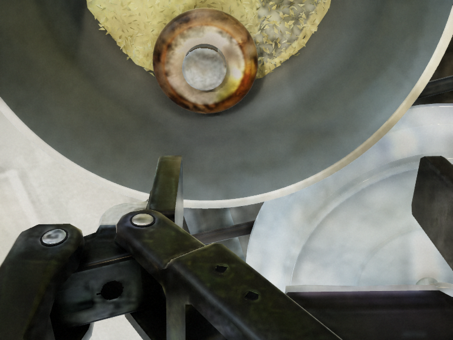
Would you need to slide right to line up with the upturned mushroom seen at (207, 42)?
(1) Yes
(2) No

2

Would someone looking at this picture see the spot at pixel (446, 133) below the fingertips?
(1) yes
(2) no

2

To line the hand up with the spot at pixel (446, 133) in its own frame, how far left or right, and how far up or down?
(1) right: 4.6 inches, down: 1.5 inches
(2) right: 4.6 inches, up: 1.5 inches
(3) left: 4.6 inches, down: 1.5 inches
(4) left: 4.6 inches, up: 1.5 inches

1

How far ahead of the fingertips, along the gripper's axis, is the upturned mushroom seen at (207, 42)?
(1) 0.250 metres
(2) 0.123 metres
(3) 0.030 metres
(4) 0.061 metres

2

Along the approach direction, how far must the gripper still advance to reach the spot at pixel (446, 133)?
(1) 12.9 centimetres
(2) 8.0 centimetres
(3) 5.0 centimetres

1

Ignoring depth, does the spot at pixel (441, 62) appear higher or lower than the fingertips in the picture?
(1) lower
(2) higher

2

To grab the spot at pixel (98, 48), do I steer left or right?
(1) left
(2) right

1

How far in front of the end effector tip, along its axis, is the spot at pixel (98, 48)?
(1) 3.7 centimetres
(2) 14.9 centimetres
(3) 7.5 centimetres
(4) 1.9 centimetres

2

